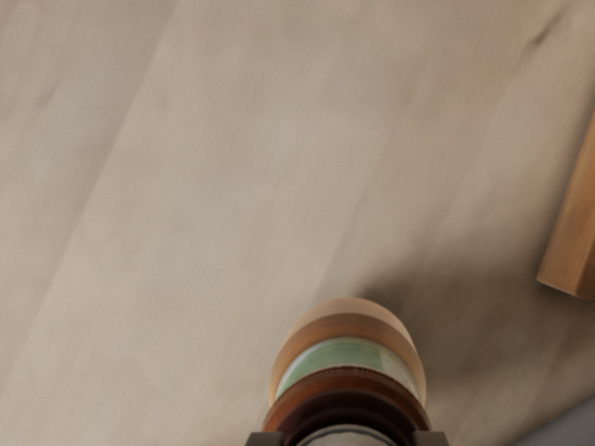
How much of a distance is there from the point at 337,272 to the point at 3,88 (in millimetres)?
154

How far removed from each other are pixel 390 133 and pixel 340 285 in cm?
6.5

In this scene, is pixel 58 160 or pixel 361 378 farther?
pixel 58 160

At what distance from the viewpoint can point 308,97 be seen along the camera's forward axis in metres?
0.318

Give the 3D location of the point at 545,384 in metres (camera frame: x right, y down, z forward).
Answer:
(0.103, 0.067, 0.317)

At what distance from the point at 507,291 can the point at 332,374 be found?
0.154 m

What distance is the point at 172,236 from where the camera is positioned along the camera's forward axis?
322mm

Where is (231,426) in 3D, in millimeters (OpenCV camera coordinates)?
(-27, 84, 323)

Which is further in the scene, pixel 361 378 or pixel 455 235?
pixel 455 235

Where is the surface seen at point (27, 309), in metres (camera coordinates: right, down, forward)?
(-0.110, 0.036, 0.325)

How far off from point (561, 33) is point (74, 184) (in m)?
0.207

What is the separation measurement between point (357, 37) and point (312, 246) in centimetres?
8.6

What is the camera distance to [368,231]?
31.8 cm

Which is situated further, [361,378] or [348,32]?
[348,32]

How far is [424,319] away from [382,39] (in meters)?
0.115

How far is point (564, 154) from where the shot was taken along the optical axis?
314mm

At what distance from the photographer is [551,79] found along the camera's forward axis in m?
0.313

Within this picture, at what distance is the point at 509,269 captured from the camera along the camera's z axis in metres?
0.316

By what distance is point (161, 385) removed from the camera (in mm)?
324

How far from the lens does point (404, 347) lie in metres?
0.242

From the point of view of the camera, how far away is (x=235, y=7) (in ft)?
1.044
